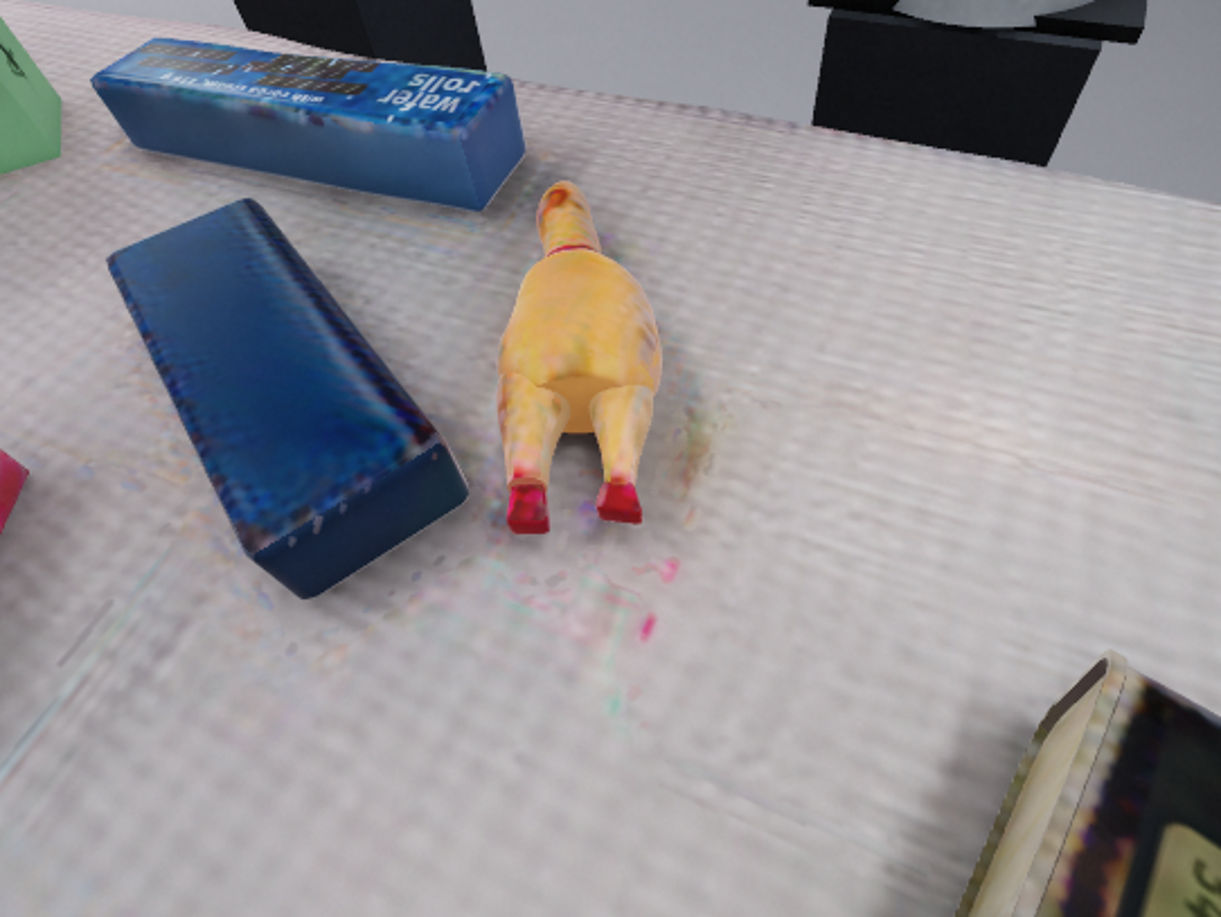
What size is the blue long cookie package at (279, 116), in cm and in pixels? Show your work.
Physical size: about 21.5 cm
Edges: (96, 93), (526, 147)
Size in the image = sqrt((526 - 96)^2 + (147 - 93)^2) = 433 px
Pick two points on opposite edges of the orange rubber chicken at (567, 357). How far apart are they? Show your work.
Physical size: about 5.1 cm
Edges: (497, 357), (662, 357)
Size in the image = 662 - 497 = 165 px
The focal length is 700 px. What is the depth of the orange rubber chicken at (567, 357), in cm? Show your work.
Distance from the camera = focal length * physical size / size in the image = 700 * 5.1 / 165 = 21.6 cm
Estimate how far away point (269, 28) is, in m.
0.600
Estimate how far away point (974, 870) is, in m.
0.157
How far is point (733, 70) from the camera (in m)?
1.766
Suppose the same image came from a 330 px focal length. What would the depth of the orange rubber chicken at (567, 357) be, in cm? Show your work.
Distance from the camera = focal length * physical size / size in the image = 330 * 5.1 / 165 = 10.2 cm
